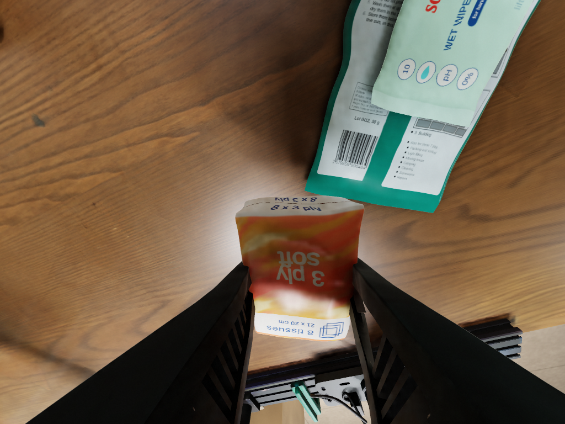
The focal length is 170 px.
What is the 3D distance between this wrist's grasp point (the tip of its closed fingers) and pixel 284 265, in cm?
2.2

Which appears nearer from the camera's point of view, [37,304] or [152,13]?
[152,13]

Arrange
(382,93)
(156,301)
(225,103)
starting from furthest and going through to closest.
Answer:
(156,301)
(225,103)
(382,93)

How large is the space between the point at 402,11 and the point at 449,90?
6.6 cm

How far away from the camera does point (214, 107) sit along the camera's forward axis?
0.169 m

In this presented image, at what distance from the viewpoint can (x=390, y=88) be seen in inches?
5.38

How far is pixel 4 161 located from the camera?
0.634 feet

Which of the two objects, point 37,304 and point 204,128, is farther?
point 37,304

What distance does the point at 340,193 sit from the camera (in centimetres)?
18.3

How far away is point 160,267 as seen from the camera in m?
0.238

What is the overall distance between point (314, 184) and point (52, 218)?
32.8 centimetres

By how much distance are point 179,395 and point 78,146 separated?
0.274 meters

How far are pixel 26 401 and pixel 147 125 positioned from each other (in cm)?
68.4

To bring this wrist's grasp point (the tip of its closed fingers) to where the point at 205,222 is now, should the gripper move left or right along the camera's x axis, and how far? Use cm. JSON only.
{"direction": "left", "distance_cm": 10.3}

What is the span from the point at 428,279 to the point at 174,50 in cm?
38.5

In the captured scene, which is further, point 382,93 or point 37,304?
point 37,304

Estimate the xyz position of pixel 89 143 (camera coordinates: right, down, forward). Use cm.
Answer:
(-20.7, -7.3, 18.4)

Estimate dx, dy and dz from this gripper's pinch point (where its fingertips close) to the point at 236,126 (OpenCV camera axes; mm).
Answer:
(-54, -115, 78)

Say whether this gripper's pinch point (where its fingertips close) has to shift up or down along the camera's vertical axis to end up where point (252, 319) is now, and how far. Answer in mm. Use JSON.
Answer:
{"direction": "down", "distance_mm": 22}

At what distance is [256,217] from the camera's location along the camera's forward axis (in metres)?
0.068

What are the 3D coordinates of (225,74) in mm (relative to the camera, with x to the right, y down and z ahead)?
(-53, -127, 159)

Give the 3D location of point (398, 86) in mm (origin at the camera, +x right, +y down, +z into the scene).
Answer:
(92, -99, 136)

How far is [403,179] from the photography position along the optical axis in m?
0.173

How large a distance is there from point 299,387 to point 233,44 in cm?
45.9

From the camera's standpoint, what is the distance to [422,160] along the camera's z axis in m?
0.167

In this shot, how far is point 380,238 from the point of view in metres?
0.213

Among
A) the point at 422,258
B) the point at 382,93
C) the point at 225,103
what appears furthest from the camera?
the point at 422,258
